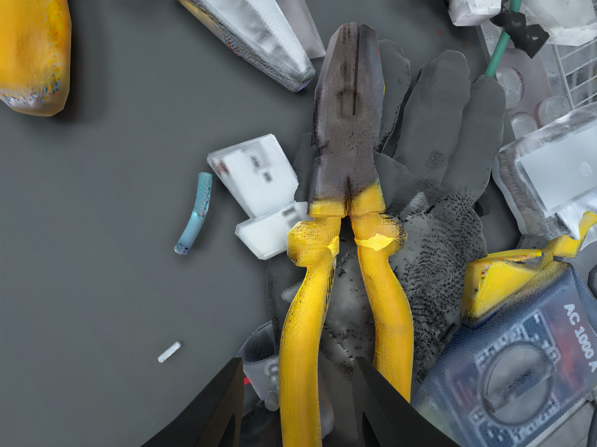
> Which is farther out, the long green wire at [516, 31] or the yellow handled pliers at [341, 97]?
long green wire
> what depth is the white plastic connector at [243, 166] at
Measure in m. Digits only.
0.135
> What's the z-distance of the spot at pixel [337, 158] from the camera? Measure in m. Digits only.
0.123
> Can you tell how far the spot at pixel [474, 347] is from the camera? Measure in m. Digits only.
0.160
